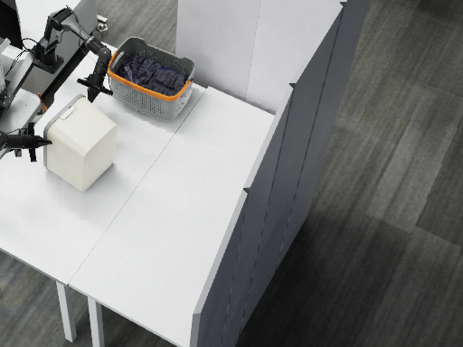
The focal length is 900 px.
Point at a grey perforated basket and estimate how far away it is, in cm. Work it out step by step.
Location: (165, 104)
Edge pixels: (137, 110), (161, 49)
Span in the image = √((161 − 137)² + (110 − 49)²) = 66 px
True span ≈ 30.5 cm
Distance = focal length × true span / span in the image = 900 × 30.5 / 66 = 415.9 cm
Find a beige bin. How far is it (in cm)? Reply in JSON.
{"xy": [80, 152], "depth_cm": 365.3}
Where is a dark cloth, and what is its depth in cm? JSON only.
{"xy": [138, 66], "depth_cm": 423.5}
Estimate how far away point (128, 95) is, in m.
4.108
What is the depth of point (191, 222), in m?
3.816
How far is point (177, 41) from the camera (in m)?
4.192
